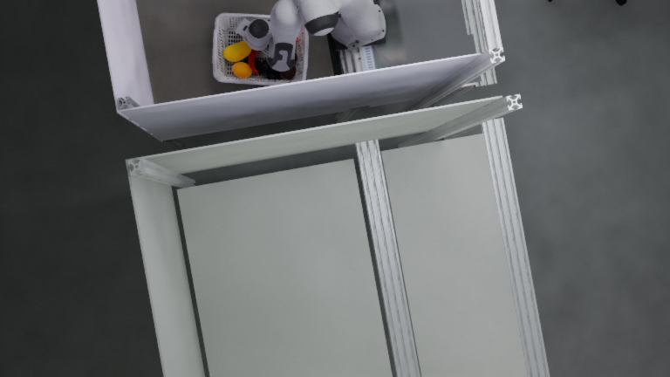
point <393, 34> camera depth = 3.12 metres
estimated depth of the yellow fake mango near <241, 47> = 3.00 metres
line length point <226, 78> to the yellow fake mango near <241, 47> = 0.13 metres
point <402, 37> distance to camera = 3.12 metres
